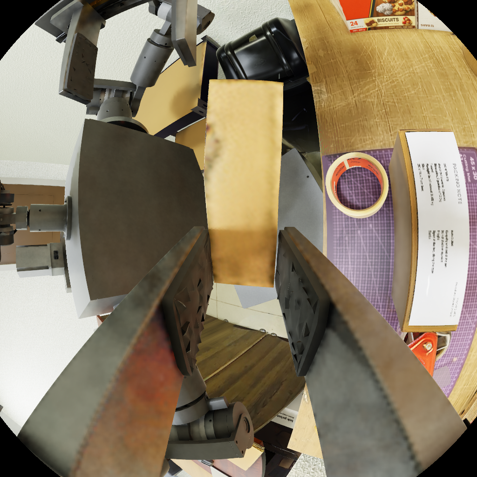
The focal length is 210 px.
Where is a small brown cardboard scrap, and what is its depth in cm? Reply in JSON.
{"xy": [250, 132], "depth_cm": 5.9}
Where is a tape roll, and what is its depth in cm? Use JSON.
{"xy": [343, 164], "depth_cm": 26.9}
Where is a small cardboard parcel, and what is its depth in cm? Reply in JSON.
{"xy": [417, 190], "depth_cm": 13.6}
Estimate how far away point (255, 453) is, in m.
0.392
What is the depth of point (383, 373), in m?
0.016
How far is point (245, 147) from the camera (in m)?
0.061
